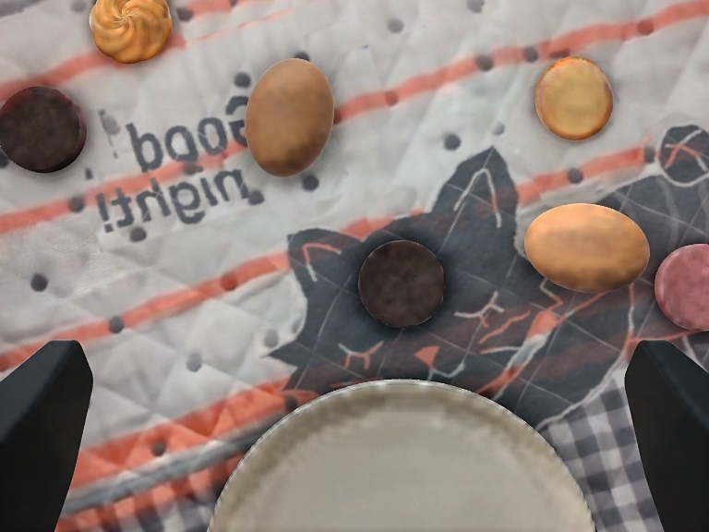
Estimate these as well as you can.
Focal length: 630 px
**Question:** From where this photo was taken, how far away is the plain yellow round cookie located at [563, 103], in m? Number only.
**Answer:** 0.330

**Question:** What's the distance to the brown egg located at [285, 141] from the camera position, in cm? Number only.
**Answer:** 30.0

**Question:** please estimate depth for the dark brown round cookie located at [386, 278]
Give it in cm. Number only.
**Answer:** 32.8

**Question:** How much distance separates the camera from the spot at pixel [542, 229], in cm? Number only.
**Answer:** 30.6

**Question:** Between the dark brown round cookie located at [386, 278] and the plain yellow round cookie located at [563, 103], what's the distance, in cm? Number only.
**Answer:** 13.0

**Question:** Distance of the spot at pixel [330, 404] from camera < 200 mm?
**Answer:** nope

